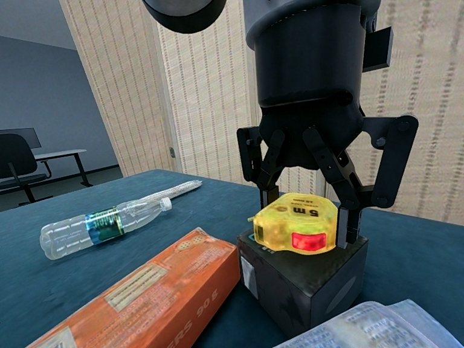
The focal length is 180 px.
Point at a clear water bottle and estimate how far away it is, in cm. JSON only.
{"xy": [88, 235], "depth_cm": 32.6}
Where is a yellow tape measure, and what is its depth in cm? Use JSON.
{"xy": [287, 223], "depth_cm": 15.1}
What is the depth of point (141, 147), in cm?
106.4
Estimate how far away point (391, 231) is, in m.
0.30
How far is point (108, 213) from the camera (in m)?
0.35
